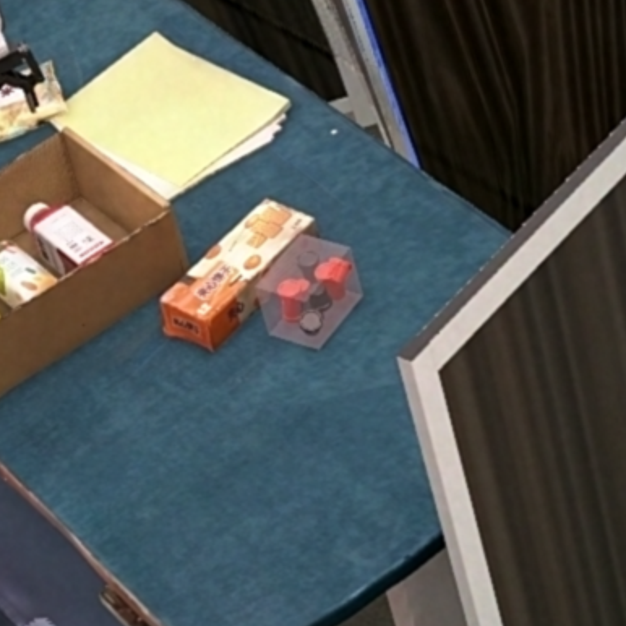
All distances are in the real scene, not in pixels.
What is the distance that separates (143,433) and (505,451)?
137.8 cm

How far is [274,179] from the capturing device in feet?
14.47

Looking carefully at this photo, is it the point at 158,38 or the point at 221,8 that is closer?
the point at 158,38

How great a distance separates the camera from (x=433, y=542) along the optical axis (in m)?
3.87

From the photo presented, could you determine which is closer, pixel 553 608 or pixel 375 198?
pixel 553 608

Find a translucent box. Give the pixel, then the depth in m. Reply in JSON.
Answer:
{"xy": [297, 282], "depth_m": 4.115}

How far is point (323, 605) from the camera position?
3821 millimetres

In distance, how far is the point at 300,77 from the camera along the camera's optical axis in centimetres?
550.7

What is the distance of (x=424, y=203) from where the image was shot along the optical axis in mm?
4310

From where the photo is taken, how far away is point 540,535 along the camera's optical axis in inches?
112.71

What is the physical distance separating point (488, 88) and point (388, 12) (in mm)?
192

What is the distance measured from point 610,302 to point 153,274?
1.51 m

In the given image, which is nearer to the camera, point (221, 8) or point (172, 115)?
point (172, 115)

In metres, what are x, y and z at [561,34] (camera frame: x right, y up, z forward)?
(0.344, 0.384, 4.501)

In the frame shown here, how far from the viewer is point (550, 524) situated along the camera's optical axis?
2870 millimetres

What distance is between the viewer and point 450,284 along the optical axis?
4.18 meters

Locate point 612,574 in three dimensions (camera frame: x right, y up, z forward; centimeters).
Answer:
(27.3, -23.9, 298.4)

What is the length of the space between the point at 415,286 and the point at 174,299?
0.31 m
